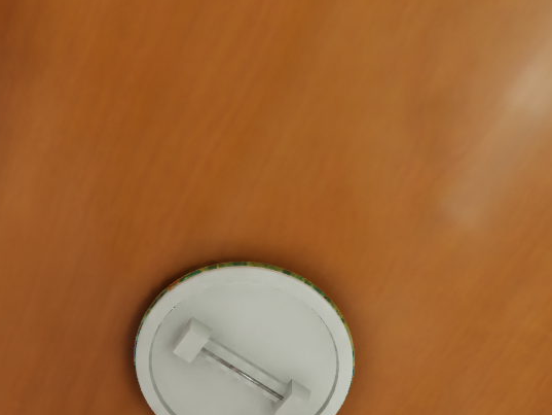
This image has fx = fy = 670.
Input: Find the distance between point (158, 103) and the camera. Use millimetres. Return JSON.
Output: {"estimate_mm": 118}
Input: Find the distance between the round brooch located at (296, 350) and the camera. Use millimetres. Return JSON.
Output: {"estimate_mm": 130}
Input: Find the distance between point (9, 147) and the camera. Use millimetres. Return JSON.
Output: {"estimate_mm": 120}
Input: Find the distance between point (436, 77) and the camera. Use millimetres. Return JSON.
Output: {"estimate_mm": 117}
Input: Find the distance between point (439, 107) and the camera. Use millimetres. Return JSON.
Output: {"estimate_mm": 119}
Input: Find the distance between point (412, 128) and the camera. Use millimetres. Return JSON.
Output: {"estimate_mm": 120}
